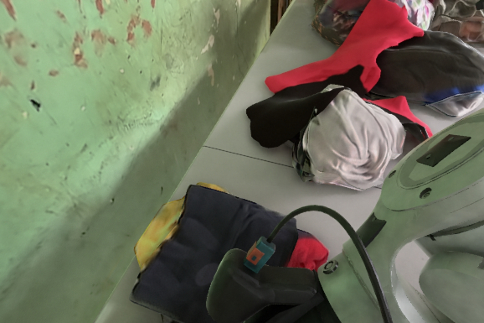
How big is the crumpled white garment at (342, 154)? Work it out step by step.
Real span ≈ 12.4 cm
Edge pixels: (326, 183), (372, 105)
Apparent span = √((372 - 326)² + (183 - 105)²) = 91 px
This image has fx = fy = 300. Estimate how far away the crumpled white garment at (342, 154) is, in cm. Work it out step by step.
Distance = focal length · real span / apparent span = 300 · 12.4 / 91 = 40.9 cm
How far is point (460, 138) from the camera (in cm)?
14.2
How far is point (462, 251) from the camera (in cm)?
13.2
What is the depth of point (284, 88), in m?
0.557
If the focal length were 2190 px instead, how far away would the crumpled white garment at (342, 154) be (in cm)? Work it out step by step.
Distance = focal length · real span / apparent span = 2190 · 12.4 / 91 = 298.4 cm
